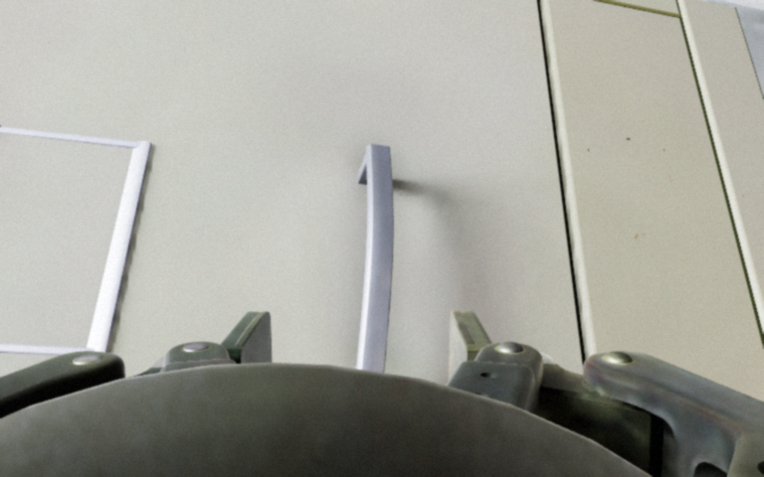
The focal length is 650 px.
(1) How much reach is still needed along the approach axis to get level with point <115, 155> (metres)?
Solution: 0.086 metres
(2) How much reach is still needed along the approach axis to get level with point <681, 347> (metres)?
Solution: 0.099 metres
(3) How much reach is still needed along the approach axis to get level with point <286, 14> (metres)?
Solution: 0.145 metres
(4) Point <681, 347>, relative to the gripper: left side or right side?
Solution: Right
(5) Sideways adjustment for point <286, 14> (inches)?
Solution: 1.5 inches to the left
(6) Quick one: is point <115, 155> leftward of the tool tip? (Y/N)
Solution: Y
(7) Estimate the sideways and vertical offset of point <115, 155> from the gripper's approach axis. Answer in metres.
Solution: 0.097 metres to the left, 0.051 metres up
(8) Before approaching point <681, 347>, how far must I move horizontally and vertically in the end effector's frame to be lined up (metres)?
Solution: 0.132 metres to the right, 0.028 metres down
